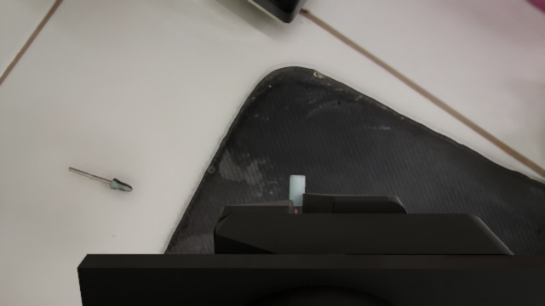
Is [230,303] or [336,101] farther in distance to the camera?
[336,101]

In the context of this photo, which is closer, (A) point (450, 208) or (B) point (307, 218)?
(B) point (307, 218)

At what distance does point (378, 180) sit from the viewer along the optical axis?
1.004 ft

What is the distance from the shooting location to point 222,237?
119 millimetres

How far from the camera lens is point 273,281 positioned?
4.04 inches

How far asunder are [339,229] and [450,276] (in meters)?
0.030

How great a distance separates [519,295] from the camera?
103 millimetres

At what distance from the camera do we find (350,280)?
0.336 ft

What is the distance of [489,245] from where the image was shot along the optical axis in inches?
4.38

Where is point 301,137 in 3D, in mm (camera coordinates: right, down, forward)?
(18, -10, 307)

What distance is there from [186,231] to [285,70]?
11.9 cm

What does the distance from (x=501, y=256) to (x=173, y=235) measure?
0.227m

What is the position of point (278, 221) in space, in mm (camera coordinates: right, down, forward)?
(2, 18, 125)

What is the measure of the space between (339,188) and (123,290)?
8.46 inches

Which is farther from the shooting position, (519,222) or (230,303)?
(519,222)

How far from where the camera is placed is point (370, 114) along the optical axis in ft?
1.011

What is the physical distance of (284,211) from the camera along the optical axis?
12.9 centimetres

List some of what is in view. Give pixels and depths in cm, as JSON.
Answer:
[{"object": "green cone grinding bur", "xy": [124, 188], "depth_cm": 30.0}]
